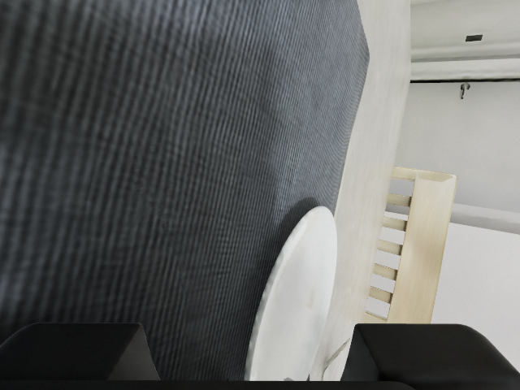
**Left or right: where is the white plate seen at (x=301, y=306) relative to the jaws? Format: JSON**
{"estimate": "right"}

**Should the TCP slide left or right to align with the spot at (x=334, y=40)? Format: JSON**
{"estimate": "right"}

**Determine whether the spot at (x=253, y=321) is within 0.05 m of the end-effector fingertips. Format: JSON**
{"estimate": true}

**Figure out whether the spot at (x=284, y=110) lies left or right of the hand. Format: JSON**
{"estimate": "right"}

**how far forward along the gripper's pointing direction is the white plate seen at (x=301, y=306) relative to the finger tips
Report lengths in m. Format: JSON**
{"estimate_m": 0.059}

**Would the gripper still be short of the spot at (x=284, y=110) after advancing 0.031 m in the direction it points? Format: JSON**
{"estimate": true}

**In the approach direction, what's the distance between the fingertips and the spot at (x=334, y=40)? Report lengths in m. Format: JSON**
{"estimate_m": 0.115}

